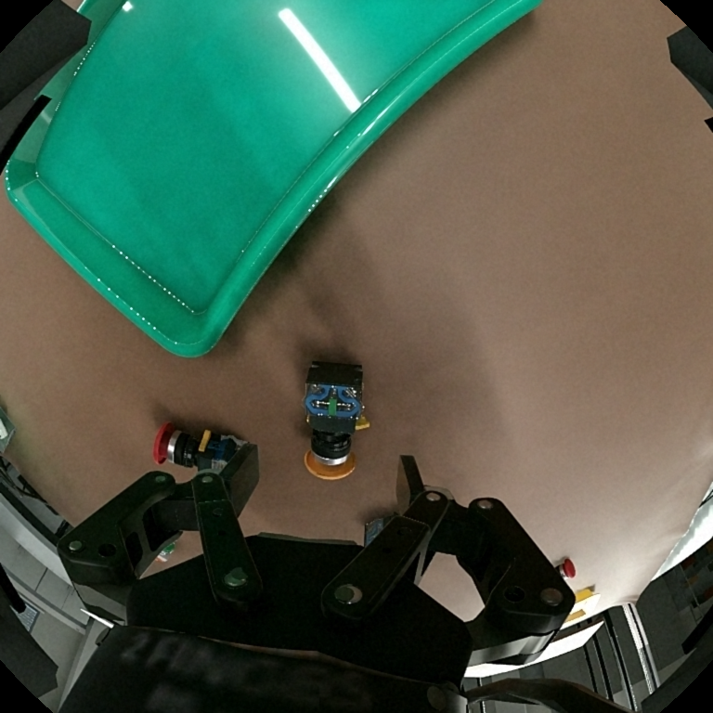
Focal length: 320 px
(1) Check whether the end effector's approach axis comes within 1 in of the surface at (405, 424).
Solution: No
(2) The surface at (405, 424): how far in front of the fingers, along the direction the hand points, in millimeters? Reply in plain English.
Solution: The fingertips would draw even with the surface at (405, 424) after a forward move of 82 mm.
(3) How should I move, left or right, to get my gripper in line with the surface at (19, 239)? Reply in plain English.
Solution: Relative to the end effector, the surface at (19, 239) falls on the left.
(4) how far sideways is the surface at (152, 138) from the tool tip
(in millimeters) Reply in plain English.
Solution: Measured sideways from the fingers, the position of the surface at (152, 138) is 114 mm to the left.
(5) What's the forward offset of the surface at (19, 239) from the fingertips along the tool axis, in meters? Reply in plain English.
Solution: Ignoring sideways offset, the surface at (19, 239) is ahead of the fingertips along the gripper's axis by 0.029 m.
